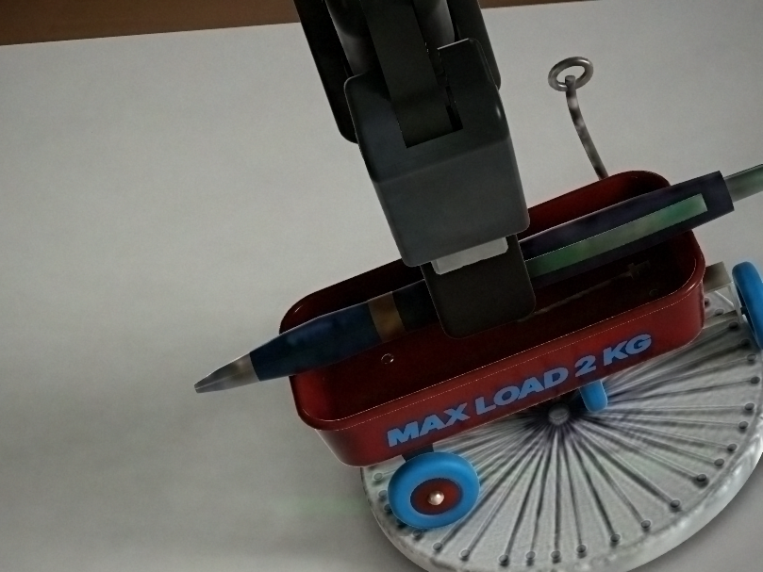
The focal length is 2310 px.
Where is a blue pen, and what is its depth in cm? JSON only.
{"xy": [689, 206], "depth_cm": 51.7}
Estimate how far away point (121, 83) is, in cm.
75.1
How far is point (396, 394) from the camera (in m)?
0.55
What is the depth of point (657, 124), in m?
0.64
